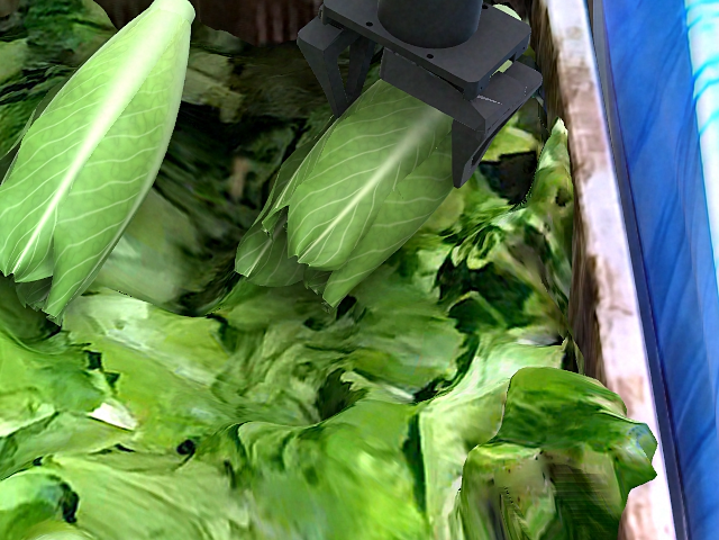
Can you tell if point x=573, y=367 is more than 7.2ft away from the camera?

no

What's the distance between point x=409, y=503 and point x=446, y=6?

0.9ft

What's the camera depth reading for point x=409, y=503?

4.0ft

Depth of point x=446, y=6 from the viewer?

3.9ft

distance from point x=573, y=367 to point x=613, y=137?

0.5ft

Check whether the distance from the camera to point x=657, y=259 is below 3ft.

no

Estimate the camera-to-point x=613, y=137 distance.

4.4ft

